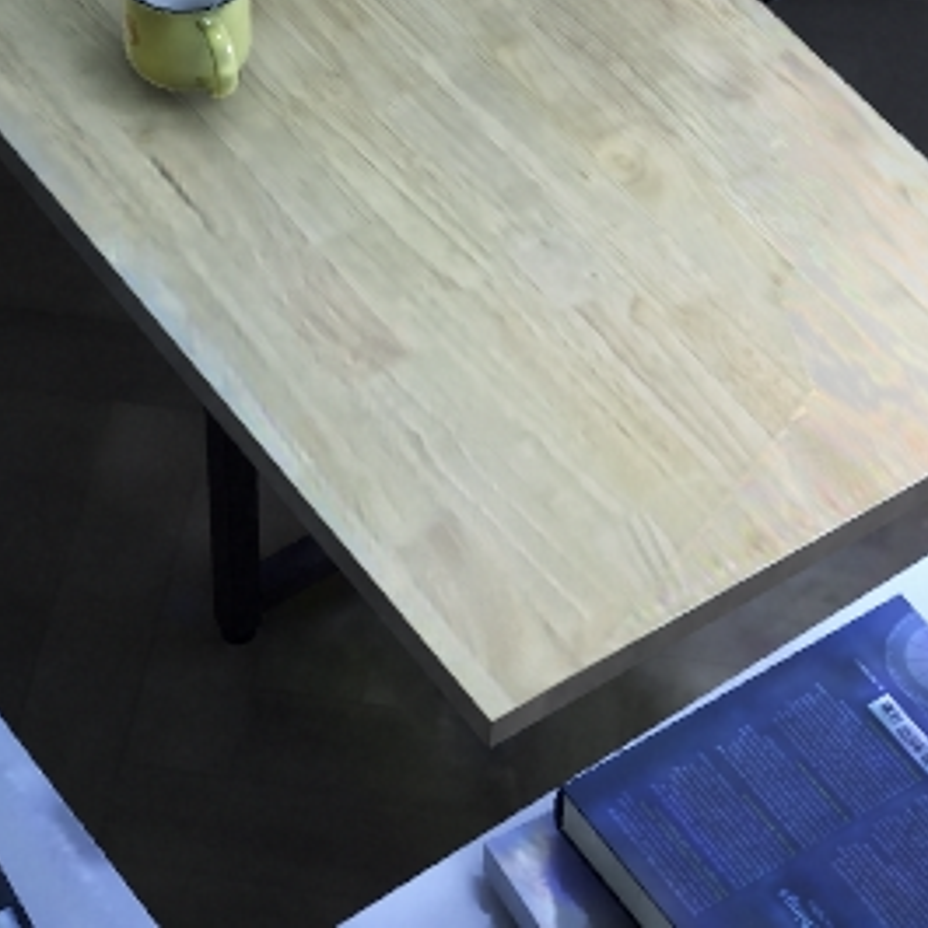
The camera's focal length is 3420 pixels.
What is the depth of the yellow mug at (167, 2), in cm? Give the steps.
Actual size ≈ 8.4 cm
Opposite edges: (123, 0), (248, 7)
Apparent size = √((248 - 123)² + (7 - 0)²) = 125 px
Depth = focal length · actual size / apparent size = 3420 · 8.4 / 125 = 229.8 cm
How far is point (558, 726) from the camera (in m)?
2.833
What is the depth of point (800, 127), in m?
2.338
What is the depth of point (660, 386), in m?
2.187
